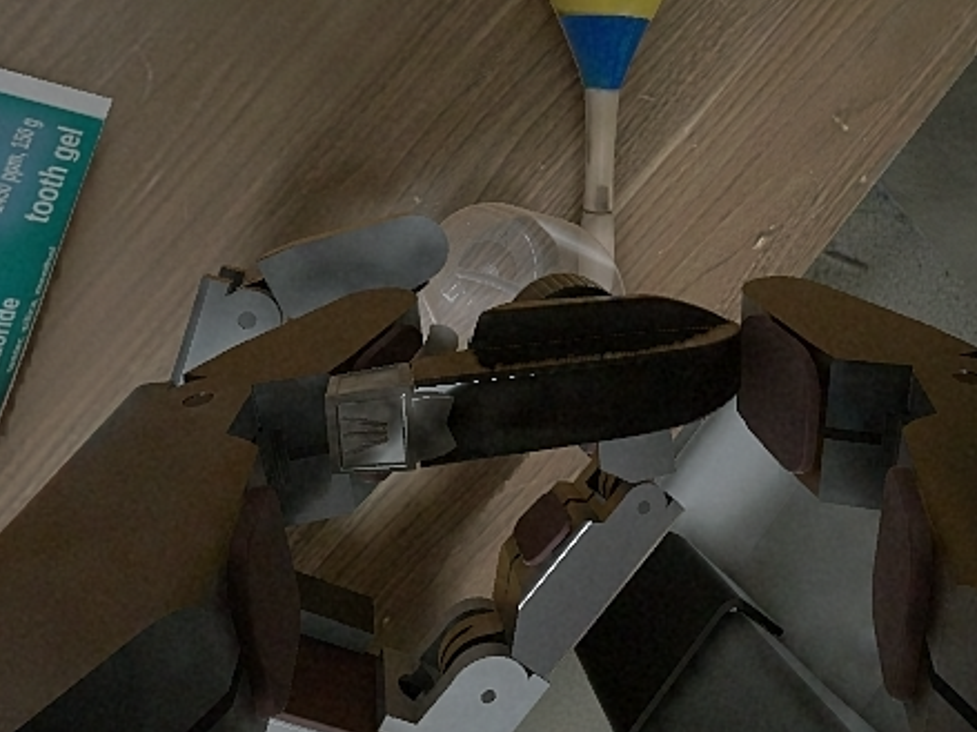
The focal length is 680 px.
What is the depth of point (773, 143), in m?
0.379
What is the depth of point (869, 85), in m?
0.395
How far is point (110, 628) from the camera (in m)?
0.074
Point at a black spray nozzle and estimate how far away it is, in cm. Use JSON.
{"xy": [521, 370], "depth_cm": 12.4}
